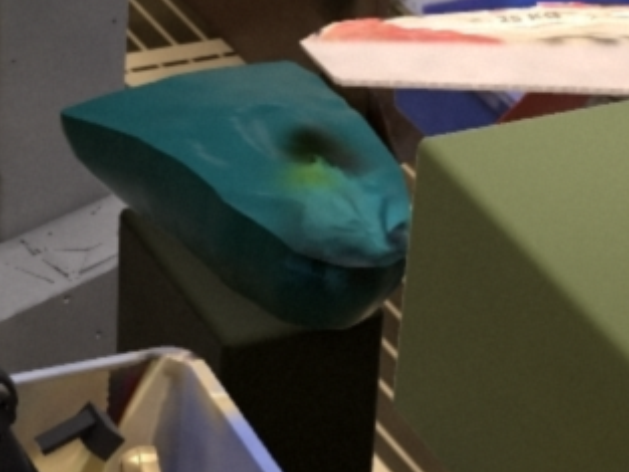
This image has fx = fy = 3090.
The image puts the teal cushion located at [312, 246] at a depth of 2.81 meters.
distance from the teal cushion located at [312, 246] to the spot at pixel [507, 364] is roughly 0.57 meters
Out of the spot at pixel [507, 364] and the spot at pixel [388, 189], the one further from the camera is the spot at pixel [388, 189].
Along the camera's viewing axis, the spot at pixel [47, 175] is 3.21 meters out.
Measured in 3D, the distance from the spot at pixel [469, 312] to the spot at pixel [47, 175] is 1.00 meters.
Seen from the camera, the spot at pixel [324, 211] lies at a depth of 2.83 meters.
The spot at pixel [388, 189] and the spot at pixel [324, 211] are 0.07 meters apart.
